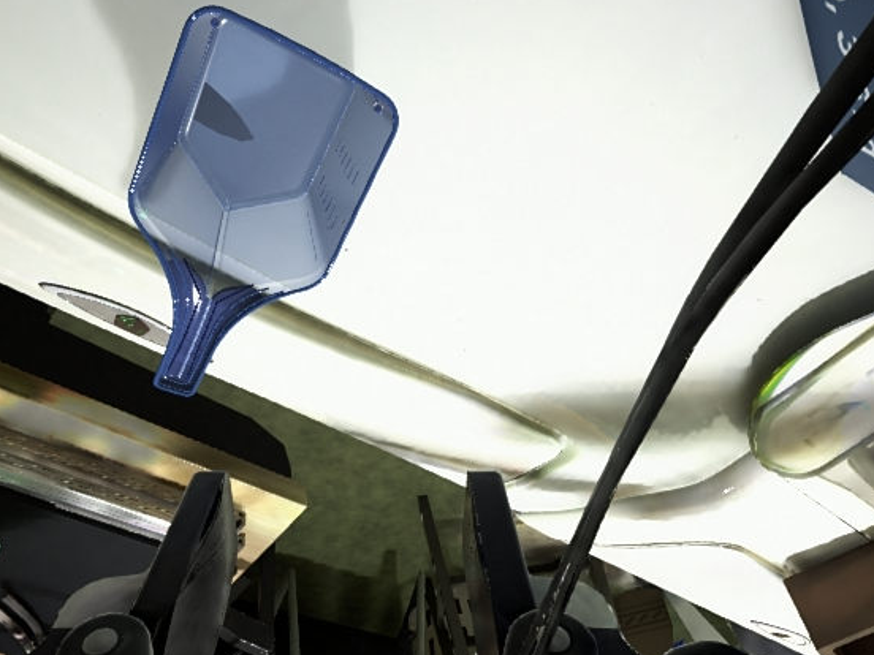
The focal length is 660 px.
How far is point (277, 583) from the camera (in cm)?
200.2
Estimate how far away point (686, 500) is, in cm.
45.0
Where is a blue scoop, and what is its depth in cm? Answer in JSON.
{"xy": [287, 116], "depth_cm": 25.2}
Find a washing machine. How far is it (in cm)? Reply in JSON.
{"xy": [108, 274], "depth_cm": 31.3}
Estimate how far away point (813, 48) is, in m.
0.255
